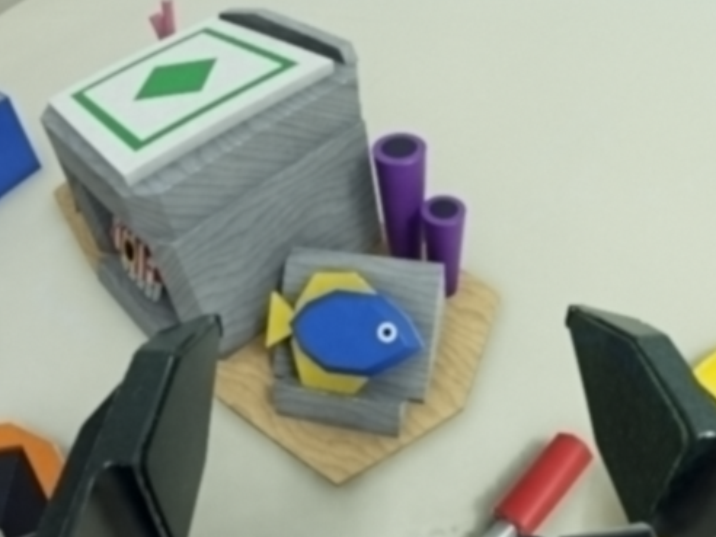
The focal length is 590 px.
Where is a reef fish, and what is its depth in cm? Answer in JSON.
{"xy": [348, 342], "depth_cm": 22.9}
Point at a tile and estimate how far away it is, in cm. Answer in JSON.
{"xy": [198, 66], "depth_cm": 26.3}
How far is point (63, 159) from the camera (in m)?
0.27
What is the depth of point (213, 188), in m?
0.22
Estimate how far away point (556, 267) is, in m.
0.29
